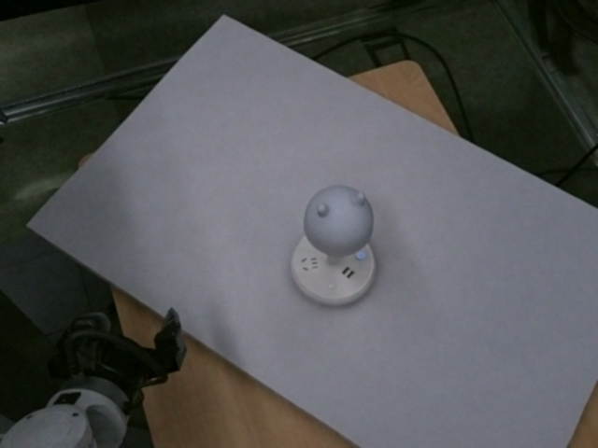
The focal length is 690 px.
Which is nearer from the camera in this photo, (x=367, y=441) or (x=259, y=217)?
(x=367, y=441)

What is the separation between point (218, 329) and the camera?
3.152ft

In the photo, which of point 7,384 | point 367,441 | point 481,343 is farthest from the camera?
point 7,384

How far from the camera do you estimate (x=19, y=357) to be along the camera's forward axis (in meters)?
1.076

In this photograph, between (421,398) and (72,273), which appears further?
(72,273)

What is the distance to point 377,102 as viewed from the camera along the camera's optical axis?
1.137 metres

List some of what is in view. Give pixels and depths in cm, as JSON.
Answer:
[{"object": "white desk lamp", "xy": [330, 274], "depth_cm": 96.8}]

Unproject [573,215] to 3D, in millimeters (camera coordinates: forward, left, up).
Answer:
(1048, -416, 13)

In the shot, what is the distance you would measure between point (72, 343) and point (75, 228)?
40.7cm

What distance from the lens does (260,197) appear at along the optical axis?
1055 mm

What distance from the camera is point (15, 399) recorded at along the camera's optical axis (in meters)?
1.215

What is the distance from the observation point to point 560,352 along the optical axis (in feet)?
3.122

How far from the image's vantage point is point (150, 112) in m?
1.123

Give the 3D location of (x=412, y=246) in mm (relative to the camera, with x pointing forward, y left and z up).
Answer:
(1021, -168, -34)

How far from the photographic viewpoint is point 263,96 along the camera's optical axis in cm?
114.0

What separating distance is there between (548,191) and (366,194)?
0.919ft

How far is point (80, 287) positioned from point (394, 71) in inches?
33.67

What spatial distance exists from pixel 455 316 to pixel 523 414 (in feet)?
0.511
